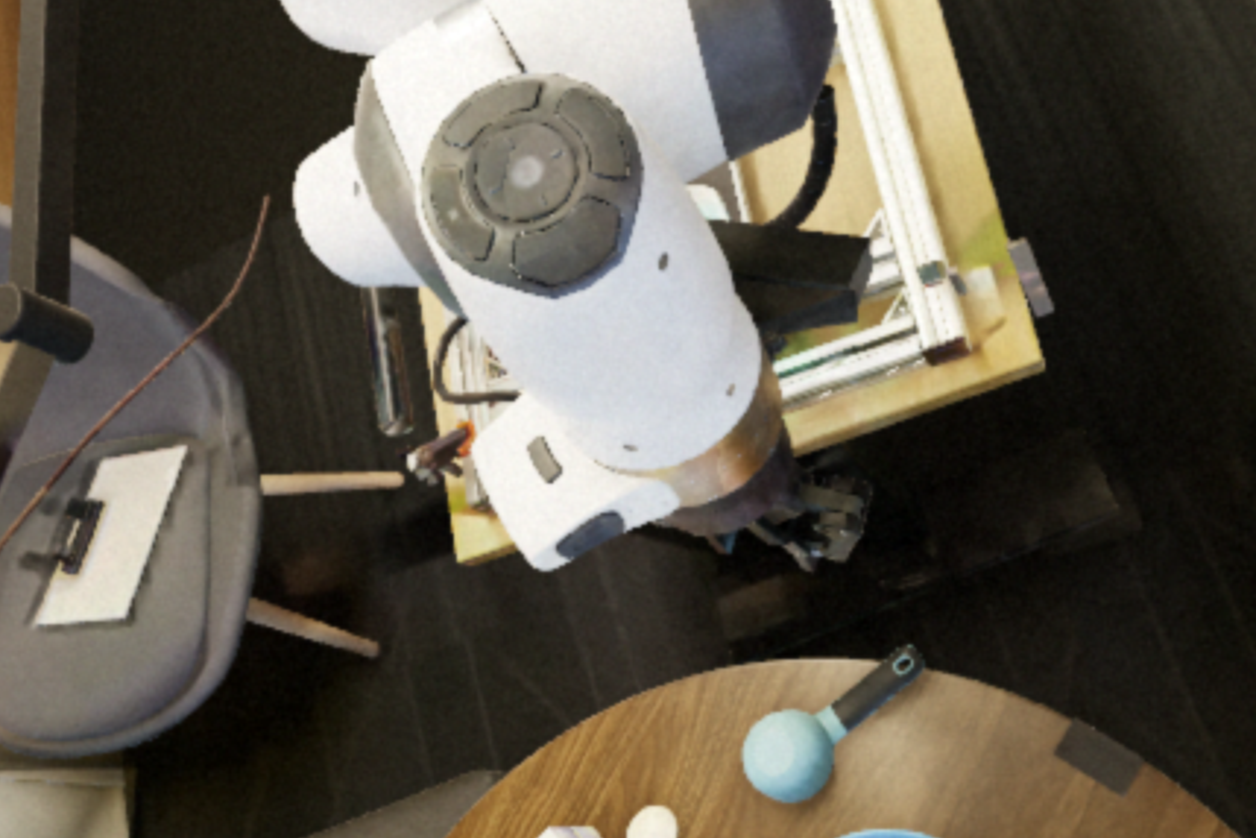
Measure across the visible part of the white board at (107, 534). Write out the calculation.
Actual size ≈ 26.6 cm
Edge pixels: (75, 624), (136, 454)
Size in the image = √((136 − 75)² + (624 − 454)²) = 181 px
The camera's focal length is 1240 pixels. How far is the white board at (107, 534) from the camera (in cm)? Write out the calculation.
Distance from the camera = focal length × actual size ÷ size in the image = 1240 × 26.6 ÷ 181 = 182.2 cm
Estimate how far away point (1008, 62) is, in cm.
209.4
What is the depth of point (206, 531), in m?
1.85
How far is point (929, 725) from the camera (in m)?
0.82
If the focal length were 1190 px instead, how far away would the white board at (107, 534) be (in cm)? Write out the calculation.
Distance from the camera = focal length × actual size ÷ size in the image = 1190 × 26.6 ÷ 181 = 174.9 cm
